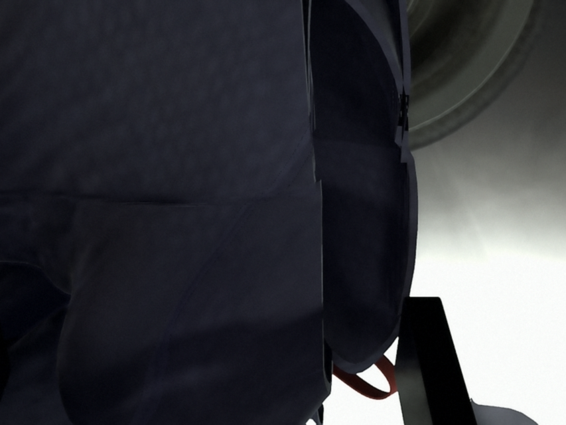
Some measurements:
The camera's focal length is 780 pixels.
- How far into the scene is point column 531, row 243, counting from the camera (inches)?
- approx. 9.2 in
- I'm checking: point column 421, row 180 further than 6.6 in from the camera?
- yes
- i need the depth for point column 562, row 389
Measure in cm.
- approx. 24.3 cm
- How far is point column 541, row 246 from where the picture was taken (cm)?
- approx. 23.4 cm
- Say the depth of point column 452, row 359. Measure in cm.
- approx. 13.8 cm
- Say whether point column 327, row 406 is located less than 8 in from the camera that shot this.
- no
